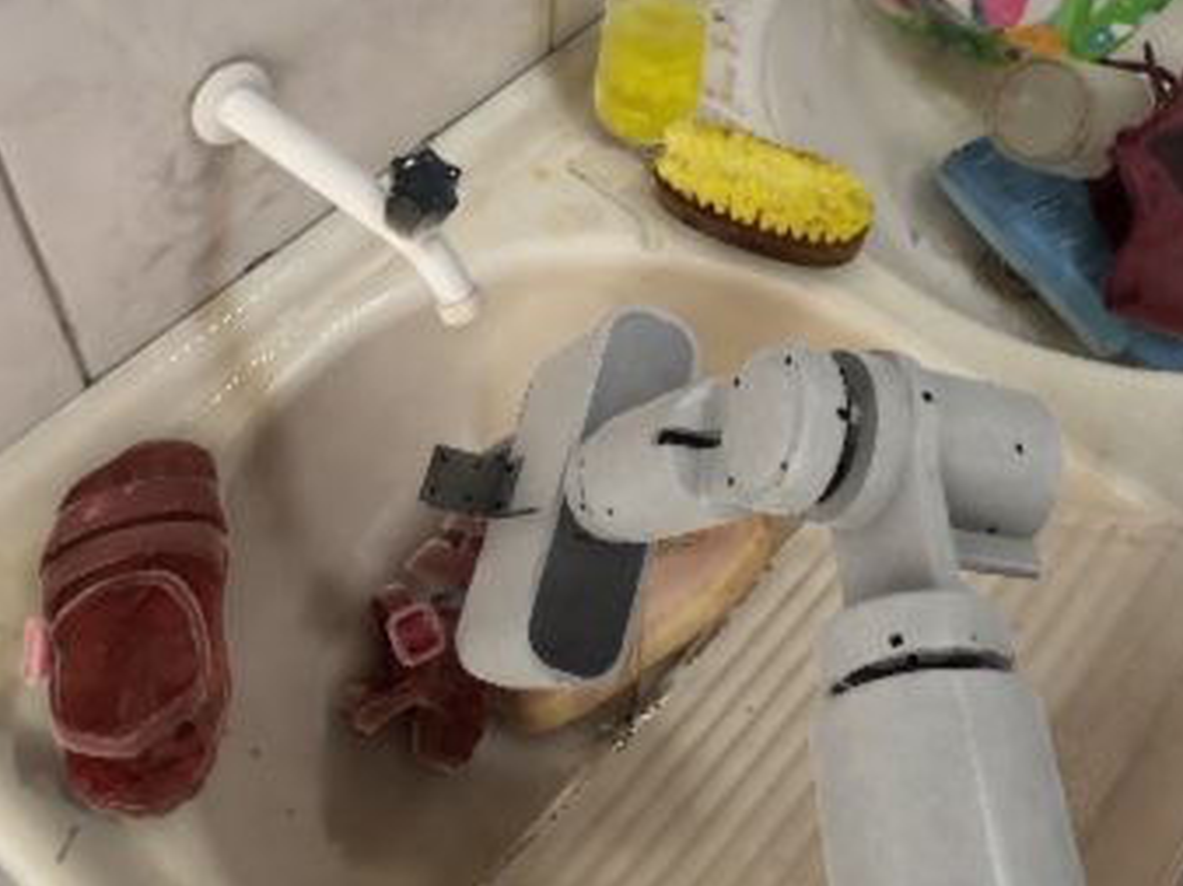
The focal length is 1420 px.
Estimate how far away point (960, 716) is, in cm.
39.9
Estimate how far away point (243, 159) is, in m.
0.658
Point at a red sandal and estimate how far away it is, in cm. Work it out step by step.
Pixel: (138, 544)
Edge pixels: (25, 632), (227, 626)
Apparent size = sqrt((227 - 25)^2 + (632 - 626)^2) = 202 px
True size ≈ 8.3 cm
Distance from the camera = focal length * true size / apparent size = 1420 * 8.3 / 202 = 58.3 cm
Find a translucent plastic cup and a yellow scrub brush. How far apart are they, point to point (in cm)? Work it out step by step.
Translucent plastic cup: pixel (1041, 106), depth ≈ 92.2 cm
Yellow scrub brush: pixel (729, 190), depth ≈ 77.0 cm
Gap in the image plane ≈ 22.0 cm
Depth gap = 92.2 - 77.0 = 15.2 cm
Straight-line distance = sqrt(gap in the image plane^2 + depth gap^2) = sqrt(22.0^2 + 15.2^2) = 26.7 cm
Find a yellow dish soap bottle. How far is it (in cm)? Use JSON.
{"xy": [649, 68], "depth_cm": 77.8}
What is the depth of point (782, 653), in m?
0.715
